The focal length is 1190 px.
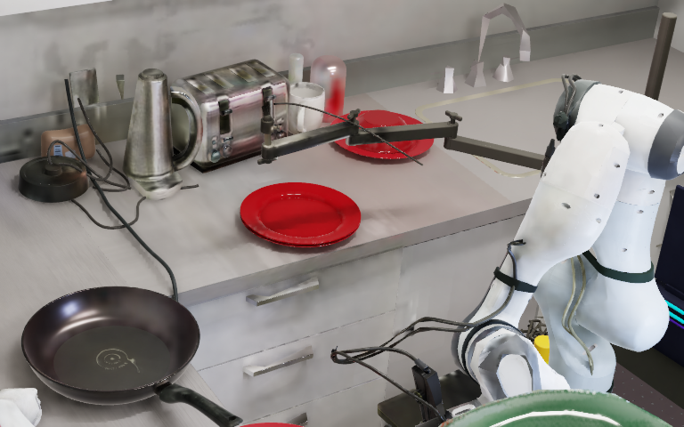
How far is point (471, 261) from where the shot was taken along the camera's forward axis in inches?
110.07

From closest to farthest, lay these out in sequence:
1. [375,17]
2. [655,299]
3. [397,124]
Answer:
[655,299] < [397,124] < [375,17]

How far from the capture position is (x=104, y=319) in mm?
2221

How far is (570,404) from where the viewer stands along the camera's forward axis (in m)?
0.305

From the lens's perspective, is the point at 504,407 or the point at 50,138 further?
the point at 50,138

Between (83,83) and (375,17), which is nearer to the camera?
(83,83)

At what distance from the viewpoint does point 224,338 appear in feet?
8.153

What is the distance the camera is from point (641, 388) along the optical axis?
2.349 m

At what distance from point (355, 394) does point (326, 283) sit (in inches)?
14.45

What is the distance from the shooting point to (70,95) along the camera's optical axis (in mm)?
2757

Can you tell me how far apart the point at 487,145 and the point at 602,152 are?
830 mm

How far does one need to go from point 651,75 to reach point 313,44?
1040 millimetres

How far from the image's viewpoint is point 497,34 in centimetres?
338.2

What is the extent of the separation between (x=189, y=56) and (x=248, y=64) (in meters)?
0.148

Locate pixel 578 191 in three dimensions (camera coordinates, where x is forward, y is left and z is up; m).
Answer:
(1.650, -0.328, 0.030)

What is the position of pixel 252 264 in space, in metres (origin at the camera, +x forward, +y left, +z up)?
(2.436, 0.184, -0.105)

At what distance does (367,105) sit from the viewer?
313.8cm
